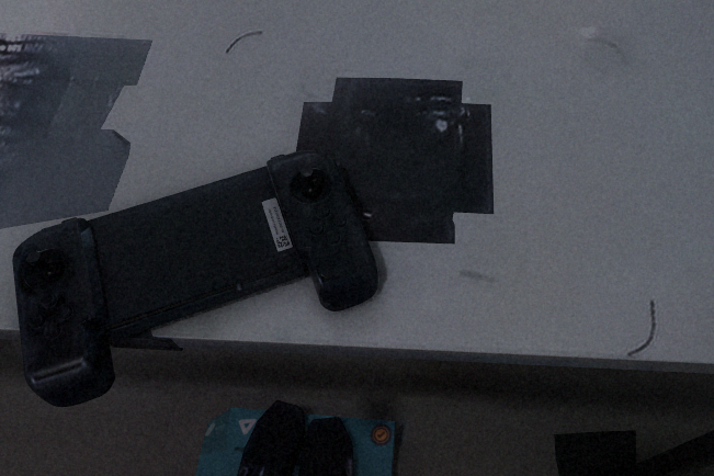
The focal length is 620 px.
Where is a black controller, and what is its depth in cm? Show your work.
Position in the image: (61, 275)
Edges: (19, 330), (356, 211)
Size in pixels = √((356 − 19)² + (330 − 211)²) = 357 px
Physical size ≈ 21.8 cm
Distance = focal length × physical size / size in pixels = 620 × 21.8 / 357 = 37.9 cm
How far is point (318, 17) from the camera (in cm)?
53.8
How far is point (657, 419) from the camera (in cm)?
113.2
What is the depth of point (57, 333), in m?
0.371
